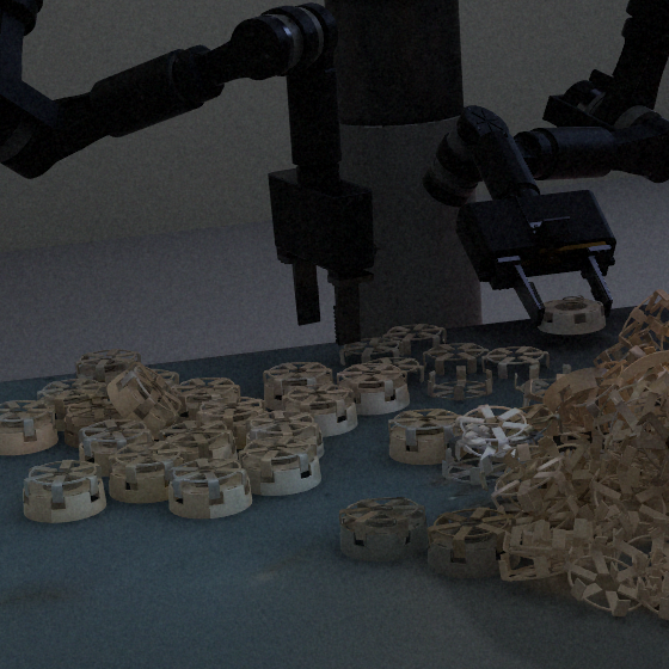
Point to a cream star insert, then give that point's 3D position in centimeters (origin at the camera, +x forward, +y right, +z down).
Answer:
(436, 342), at (196.1, 10.1, 0.8)

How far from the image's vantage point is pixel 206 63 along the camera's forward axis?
6.133 ft

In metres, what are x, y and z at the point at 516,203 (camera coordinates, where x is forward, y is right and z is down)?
(2.023, 0.186, -0.133)

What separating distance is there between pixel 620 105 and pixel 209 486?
1.041 meters

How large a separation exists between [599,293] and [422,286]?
42.0 centimetres

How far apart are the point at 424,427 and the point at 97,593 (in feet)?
1.216

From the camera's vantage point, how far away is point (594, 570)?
1398 millimetres

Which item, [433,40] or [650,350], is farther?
[433,40]

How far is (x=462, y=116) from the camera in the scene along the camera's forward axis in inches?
83.95

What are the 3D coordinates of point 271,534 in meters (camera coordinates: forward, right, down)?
(1.506, -0.048, 0.152)

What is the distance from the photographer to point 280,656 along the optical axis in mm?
1292

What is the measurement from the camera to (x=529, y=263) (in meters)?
1.986

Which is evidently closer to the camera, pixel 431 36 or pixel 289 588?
pixel 289 588

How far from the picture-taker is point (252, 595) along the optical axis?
1394 mm

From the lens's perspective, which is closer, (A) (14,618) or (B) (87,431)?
(A) (14,618)

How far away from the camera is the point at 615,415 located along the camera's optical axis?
1.596 metres

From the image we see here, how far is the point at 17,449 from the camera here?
173.0cm

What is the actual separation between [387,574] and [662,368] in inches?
13.11
